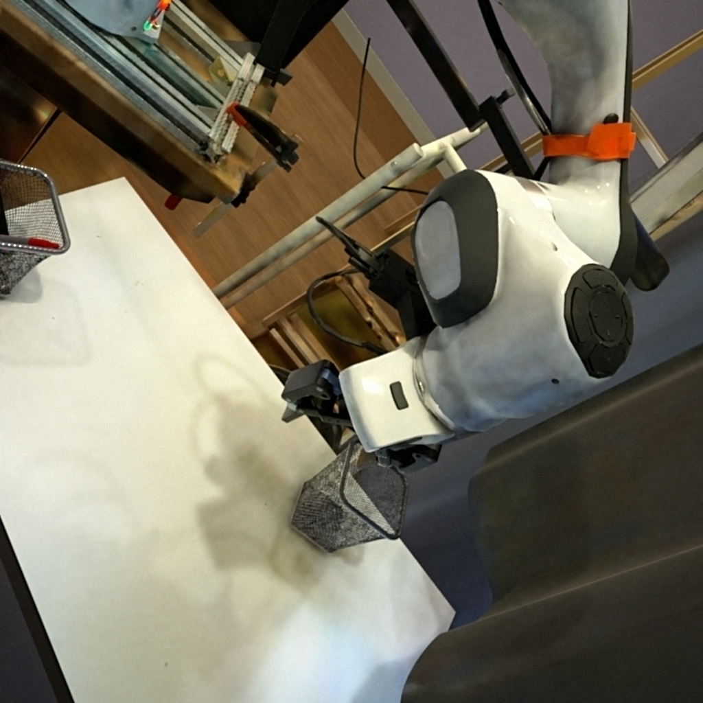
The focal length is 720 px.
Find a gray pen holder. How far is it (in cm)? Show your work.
Pixel: (309, 523)
Opposite edges: (315, 475), (398, 538)
Apparent span = sqrt((398 - 315)^2 + (538 - 475)^2) = 104 px
Real span: about 13.1 cm
Depth = focal length * real span / apparent span = 720 * 13.1 / 104 = 90.7 cm
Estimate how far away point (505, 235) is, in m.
0.469
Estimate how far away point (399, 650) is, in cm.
89.6
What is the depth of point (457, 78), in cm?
110.6
